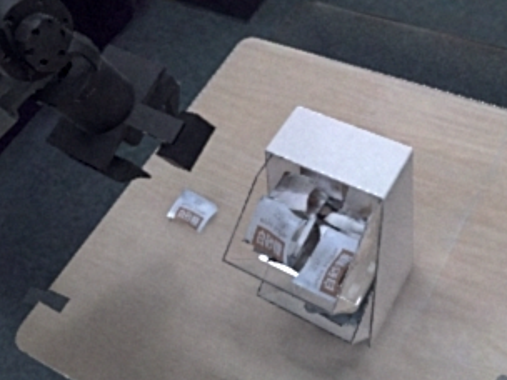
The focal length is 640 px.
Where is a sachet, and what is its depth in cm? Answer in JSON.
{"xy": [272, 227], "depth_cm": 64.5}
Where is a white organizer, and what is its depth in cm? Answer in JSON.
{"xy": [356, 154], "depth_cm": 62.9}
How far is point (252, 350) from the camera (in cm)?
77.9
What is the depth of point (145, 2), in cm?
234.2
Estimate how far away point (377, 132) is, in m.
0.954
